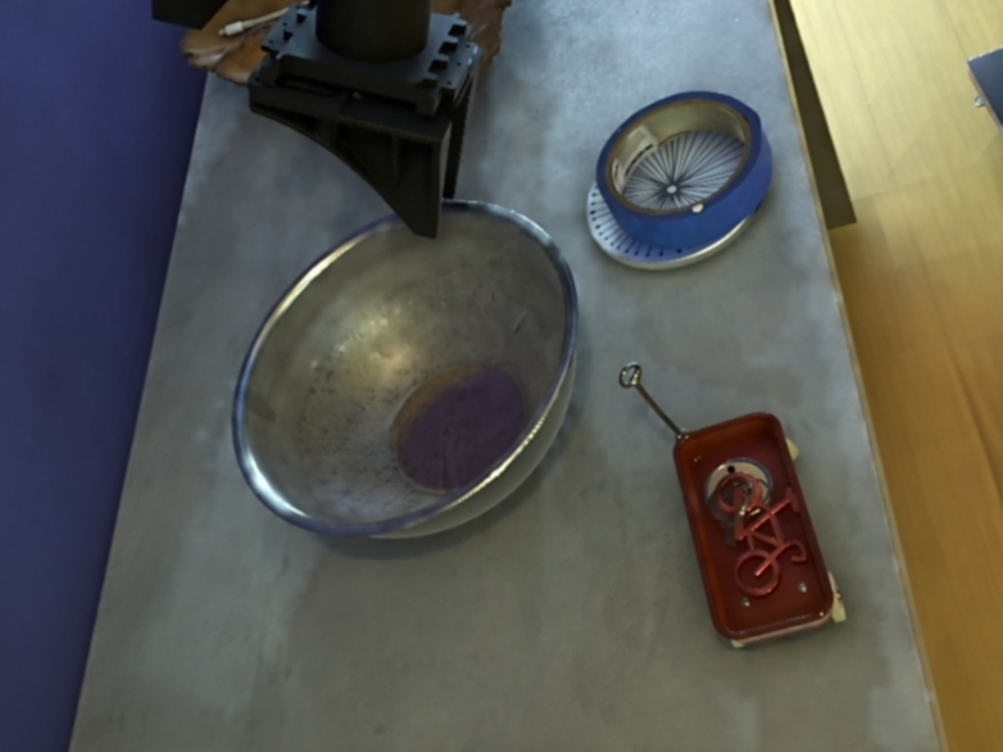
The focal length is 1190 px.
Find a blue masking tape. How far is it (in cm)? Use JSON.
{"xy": [675, 123], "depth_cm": 69.5}
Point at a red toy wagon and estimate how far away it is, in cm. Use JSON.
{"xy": [743, 616], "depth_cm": 50.5}
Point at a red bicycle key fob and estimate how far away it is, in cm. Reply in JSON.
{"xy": [740, 506], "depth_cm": 52.7}
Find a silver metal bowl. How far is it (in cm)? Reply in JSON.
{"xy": [372, 394], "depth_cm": 69.2}
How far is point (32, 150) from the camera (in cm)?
79.0
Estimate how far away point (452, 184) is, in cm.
66.6
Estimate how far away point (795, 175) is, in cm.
65.9
